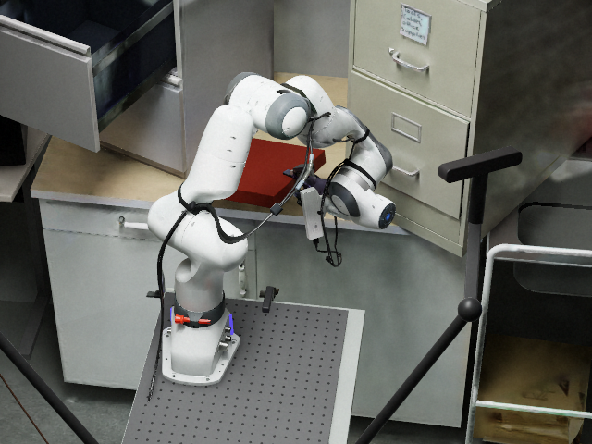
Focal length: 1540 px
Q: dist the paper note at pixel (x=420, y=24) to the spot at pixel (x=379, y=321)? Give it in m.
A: roughly 1.02m
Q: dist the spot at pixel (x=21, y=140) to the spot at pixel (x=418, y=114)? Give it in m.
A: roughly 1.27m
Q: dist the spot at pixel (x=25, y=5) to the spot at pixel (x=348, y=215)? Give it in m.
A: roughly 0.97m
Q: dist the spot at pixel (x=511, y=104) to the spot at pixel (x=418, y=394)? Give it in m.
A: roughly 1.06m
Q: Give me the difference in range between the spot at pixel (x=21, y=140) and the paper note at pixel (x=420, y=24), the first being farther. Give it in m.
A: roughly 0.81m
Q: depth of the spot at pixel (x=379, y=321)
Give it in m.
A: roughly 4.31m
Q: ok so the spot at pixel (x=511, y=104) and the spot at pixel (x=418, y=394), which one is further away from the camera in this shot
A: the spot at pixel (x=418, y=394)
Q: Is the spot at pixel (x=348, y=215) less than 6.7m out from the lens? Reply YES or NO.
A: YES
